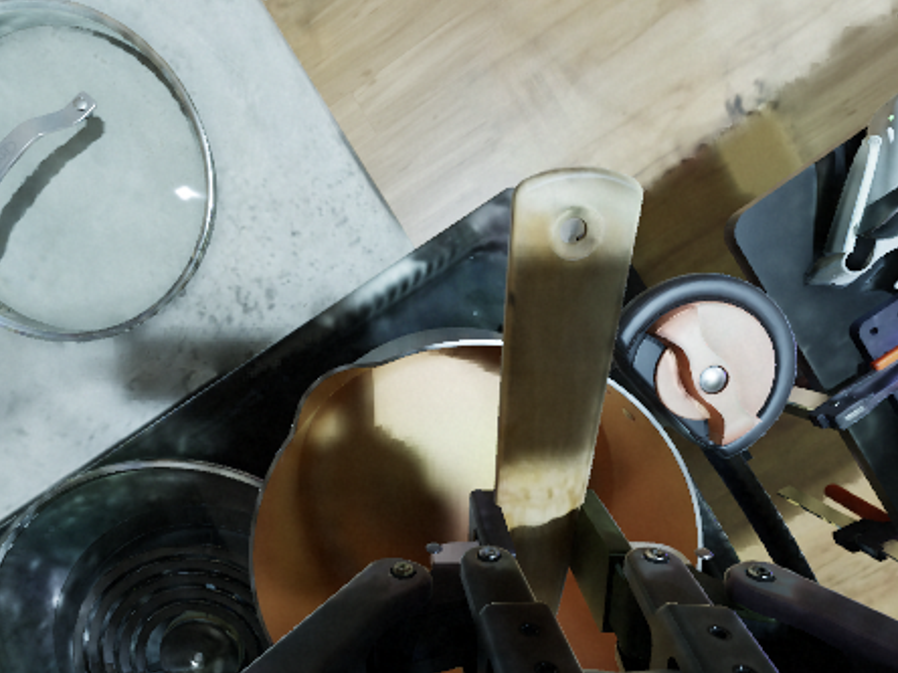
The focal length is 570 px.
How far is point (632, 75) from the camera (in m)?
1.184
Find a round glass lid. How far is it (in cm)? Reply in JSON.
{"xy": [15, 106], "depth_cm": 37.3}
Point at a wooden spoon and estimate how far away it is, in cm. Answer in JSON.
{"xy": [565, 419], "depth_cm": 13.9}
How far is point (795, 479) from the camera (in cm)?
135.3
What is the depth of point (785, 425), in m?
1.325
